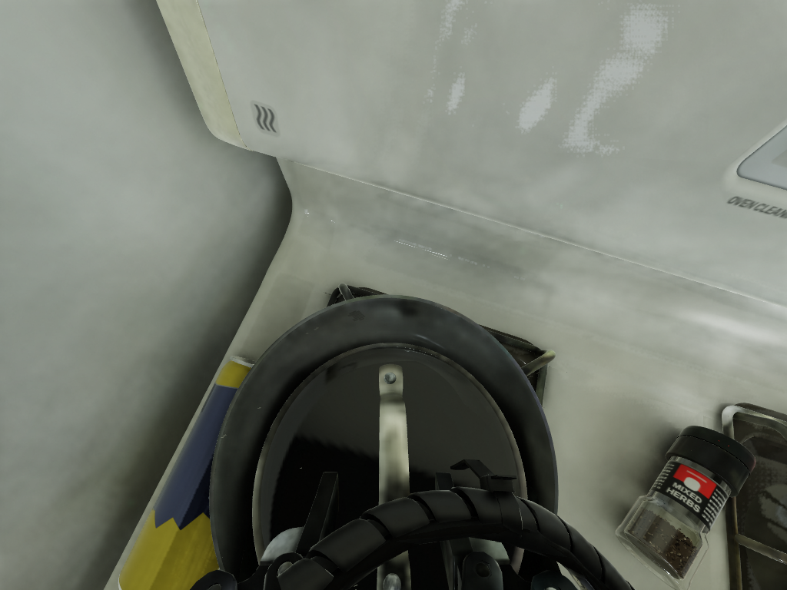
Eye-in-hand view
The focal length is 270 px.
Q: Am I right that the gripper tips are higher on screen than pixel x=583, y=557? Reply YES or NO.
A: YES
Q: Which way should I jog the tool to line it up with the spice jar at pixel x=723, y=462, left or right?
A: Right
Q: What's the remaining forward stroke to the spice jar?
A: About 7.4 cm
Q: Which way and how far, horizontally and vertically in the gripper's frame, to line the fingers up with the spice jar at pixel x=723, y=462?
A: Right by 25.7 cm, down by 4.6 cm
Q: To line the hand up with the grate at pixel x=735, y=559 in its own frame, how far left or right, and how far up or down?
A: Right by 28.4 cm, down by 13.6 cm
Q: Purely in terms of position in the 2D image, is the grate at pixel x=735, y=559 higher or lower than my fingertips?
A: Lower
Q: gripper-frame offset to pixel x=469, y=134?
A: Right by 3.8 cm, up by 16.7 cm, forward by 1.5 cm
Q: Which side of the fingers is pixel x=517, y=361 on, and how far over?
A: Right by 12.7 cm
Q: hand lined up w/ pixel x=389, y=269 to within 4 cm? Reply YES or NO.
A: NO
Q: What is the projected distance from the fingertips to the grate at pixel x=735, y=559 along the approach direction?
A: About 7.8 cm
